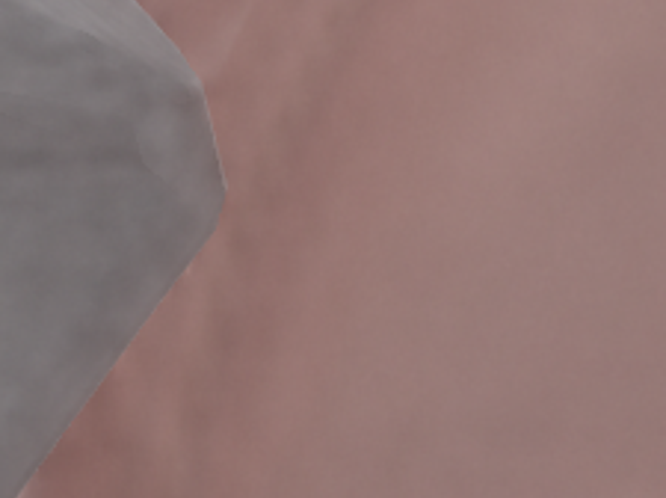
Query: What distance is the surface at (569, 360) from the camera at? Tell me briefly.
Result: The depth is 16.6 inches.
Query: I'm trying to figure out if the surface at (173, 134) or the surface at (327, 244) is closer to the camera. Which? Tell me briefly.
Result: the surface at (173, 134)
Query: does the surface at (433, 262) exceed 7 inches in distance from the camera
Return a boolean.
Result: true
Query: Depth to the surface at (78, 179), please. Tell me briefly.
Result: About 14.6 inches.
